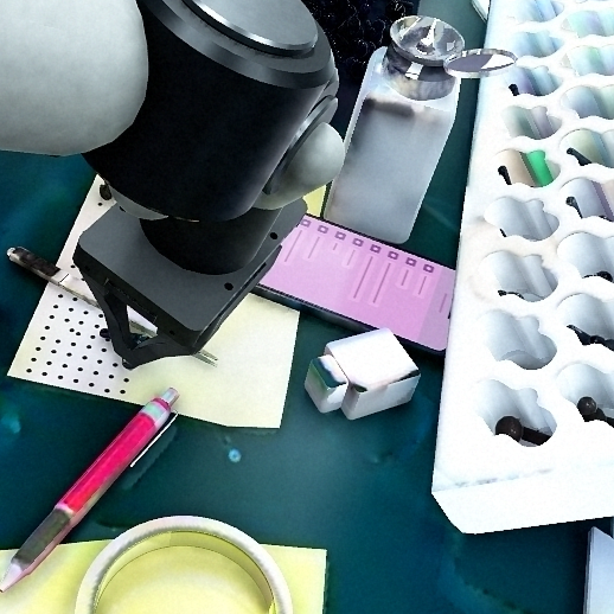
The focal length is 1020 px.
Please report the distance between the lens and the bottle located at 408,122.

582 millimetres

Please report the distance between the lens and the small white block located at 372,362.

547 millimetres

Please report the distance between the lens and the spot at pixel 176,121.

275 millimetres

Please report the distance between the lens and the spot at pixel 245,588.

471 millimetres

